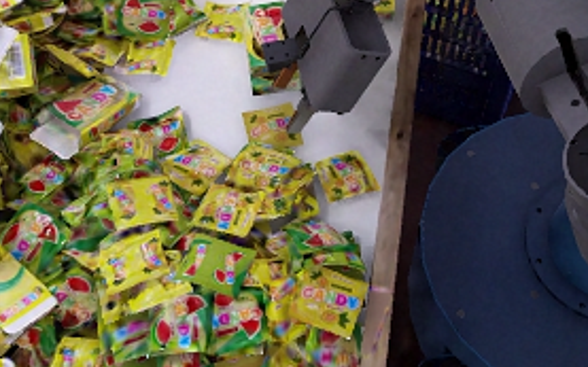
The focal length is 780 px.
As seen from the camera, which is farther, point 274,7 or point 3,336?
point 274,7

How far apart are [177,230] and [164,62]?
0.247 meters

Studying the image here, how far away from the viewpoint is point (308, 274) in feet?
2.406

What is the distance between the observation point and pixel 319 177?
83.4 centimetres

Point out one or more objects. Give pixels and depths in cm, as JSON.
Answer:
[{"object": "loose yellow sachet", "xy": [338, 177], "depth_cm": 82.7}]

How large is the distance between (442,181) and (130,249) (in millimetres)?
664

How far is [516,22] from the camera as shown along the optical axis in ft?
1.613

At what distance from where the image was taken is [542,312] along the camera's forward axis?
3.803 feet

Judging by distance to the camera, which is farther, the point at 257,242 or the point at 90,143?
the point at 90,143

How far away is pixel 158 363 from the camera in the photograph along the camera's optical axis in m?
0.708

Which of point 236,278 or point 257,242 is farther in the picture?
point 257,242

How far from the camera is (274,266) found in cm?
75.1

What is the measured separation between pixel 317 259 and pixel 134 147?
0.234 metres

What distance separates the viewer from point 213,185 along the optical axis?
0.810 metres

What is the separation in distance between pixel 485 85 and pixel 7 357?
3.601 ft

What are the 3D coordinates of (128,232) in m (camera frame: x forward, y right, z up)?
(0.760, -0.160, -0.047)

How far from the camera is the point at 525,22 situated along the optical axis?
0.486 metres

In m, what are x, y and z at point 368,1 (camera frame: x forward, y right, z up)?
(0.694, 0.066, 0.164)
